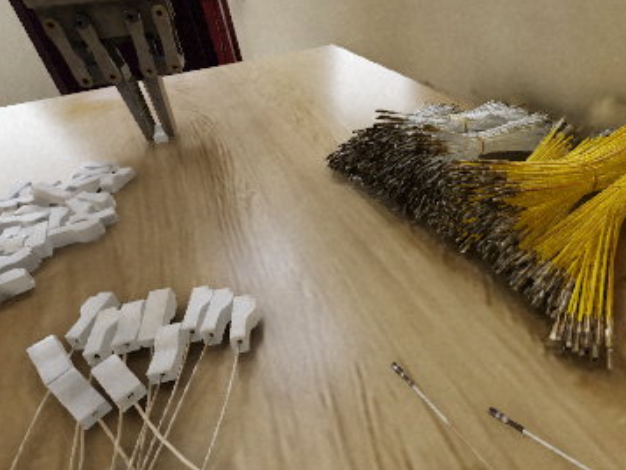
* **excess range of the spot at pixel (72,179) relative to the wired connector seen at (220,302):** 14.2 cm
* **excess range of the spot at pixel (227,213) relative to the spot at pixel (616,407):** 15.5 cm
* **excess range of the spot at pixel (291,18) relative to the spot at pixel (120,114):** 29.5 cm
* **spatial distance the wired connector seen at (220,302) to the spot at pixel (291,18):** 73.6 cm
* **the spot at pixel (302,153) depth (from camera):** 34.4 cm
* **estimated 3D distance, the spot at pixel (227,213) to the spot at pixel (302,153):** 9.0 cm
